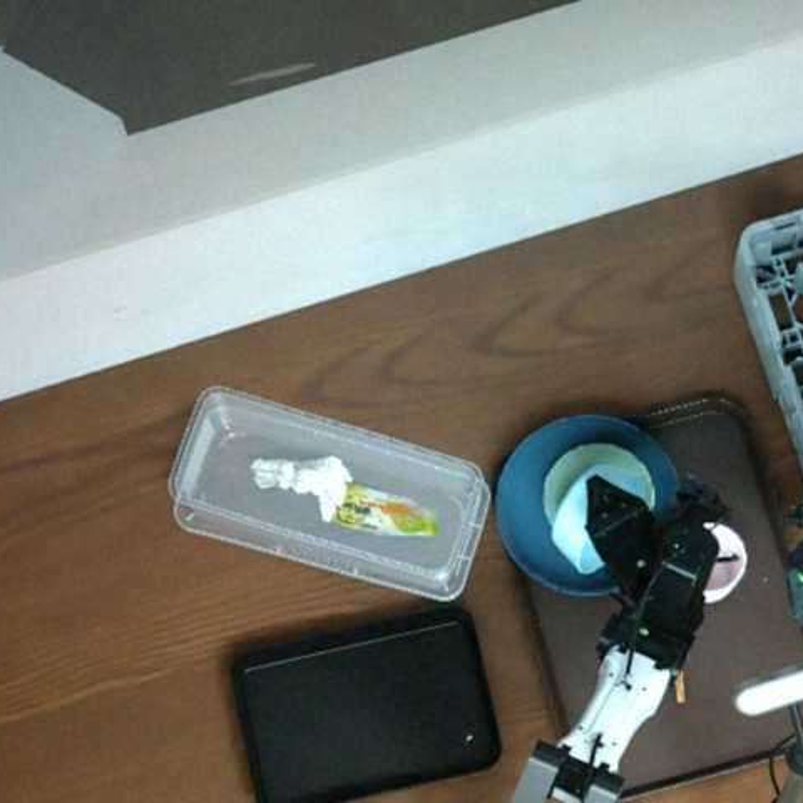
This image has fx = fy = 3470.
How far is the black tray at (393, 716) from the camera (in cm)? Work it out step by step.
True size ≈ 26.8 cm
Edges: (242, 739), (488, 683)
Apparent size = √((488 - 242)² + (739 - 683)²) = 252 px
Distance = focal length · true size / apparent size = 3470 · 26.8 / 252 = 369.0 cm
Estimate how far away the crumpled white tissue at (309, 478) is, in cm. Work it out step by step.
True size ≈ 9.0 cm
Edges: (273, 460), (344, 496)
Apparent size = √((344 - 273)² + (496 - 460)²) = 80 px
Distance = focal length · true size / apparent size = 3470 · 9.0 / 80 = 390.4 cm
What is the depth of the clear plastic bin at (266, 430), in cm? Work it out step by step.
True size ≈ 32.6 cm
Edges: (180, 444), (468, 530)
Apparent size = √((468 - 180)² + (530 - 444)²) = 301 px
Distance = focal length · true size / apparent size = 3470 · 32.6 / 301 = 375.8 cm
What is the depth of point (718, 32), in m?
3.569
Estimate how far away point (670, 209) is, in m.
3.897
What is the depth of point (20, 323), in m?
3.629
